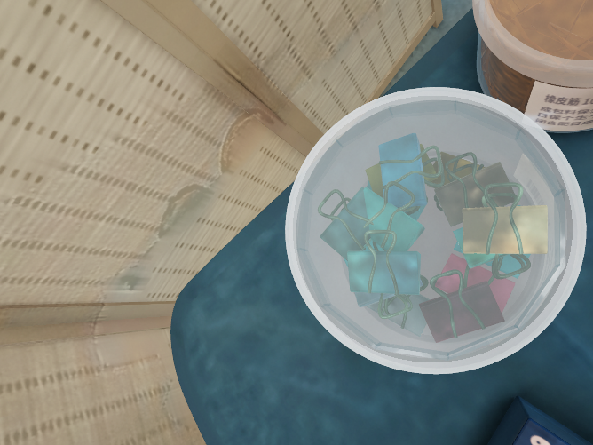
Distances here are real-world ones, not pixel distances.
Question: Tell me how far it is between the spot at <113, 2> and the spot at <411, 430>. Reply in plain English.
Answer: As the crow flies, the spot at <113, 2> to the spot at <411, 430> is 49.1 centimeters.

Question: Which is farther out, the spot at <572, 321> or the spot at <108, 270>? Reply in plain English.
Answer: Comparing the spot at <572, 321> with the spot at <108, 270>, the object at greater depth is the spot at <108, 270>.

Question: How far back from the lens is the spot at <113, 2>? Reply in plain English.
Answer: Relative to the camera, the spot at <113, 2> sits at a depth of 43.4 centimeters.

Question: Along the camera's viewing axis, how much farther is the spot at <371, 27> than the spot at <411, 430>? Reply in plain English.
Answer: The distance from the camera to the spot at <371, 27> minus the distance to the spot at <411, 430> comes out to 63.8 centimeters.

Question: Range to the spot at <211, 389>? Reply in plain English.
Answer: The estimated depth of the spot at <211, 389> from the camera is 24.4 centimeters.

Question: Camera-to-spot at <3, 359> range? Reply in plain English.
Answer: In camera coordinates, the spot at <3, 359> has a depth of 57.3 centimeters.

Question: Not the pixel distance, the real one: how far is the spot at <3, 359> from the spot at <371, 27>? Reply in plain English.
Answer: The spot at <3, 359> and the spot at <371, 27> are 87.4 centimeters apart.

